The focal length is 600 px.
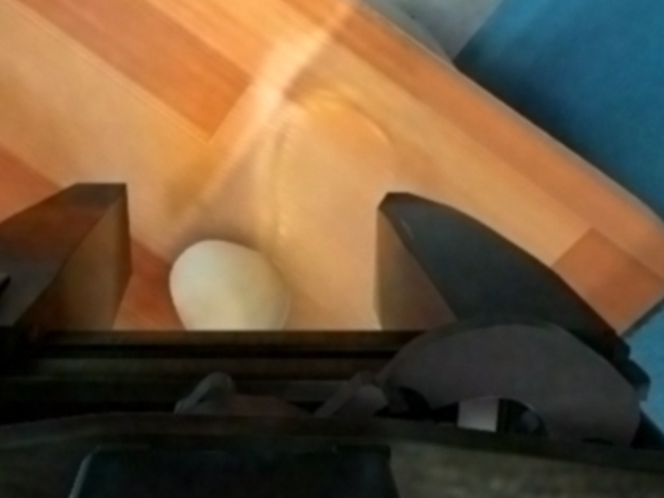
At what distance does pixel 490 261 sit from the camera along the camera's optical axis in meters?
0.095

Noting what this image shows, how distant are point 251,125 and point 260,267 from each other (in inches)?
2.13

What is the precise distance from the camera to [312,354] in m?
0.087

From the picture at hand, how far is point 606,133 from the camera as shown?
355 mm

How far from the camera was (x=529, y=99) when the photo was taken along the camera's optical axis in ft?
1.546

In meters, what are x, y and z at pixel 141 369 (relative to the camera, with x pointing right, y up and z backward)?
(-0.025, -0.014, -0.077)

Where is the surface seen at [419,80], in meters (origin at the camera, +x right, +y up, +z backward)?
(0.029, 0.064, -0.217)

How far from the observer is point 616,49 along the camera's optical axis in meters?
0.399

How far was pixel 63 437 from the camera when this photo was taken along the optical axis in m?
0.058

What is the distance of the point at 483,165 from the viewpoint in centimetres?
23.2

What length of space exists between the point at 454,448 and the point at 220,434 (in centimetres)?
2.2

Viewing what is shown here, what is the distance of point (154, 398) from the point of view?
0.252 feet

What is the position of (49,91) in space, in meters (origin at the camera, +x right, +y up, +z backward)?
(-0.118, 0.065, -0.224)

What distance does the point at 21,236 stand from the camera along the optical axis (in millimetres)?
90
